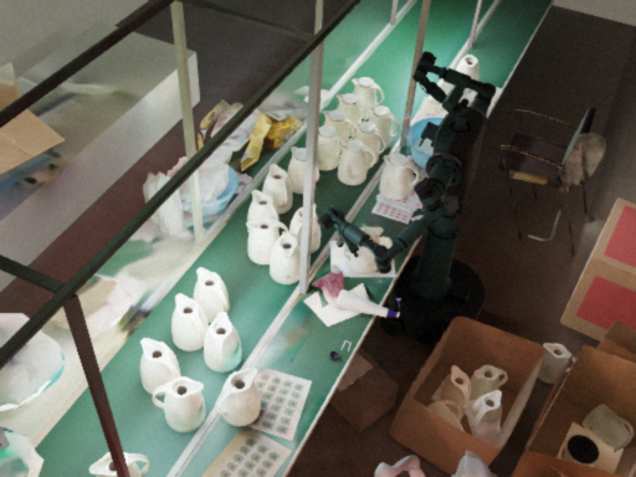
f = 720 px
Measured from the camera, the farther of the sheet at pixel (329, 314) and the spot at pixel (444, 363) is the spot at pixel (444, 363).
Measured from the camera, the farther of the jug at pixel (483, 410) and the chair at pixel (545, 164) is the chair.
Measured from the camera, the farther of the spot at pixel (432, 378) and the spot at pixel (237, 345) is the spot at pixel (432, 378).
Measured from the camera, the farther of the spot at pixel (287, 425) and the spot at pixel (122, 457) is the spot at pixel (287, 425).
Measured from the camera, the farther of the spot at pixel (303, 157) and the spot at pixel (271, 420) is the spot at pixel (303, 157).
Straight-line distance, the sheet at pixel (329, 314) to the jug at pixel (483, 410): 94 cm.
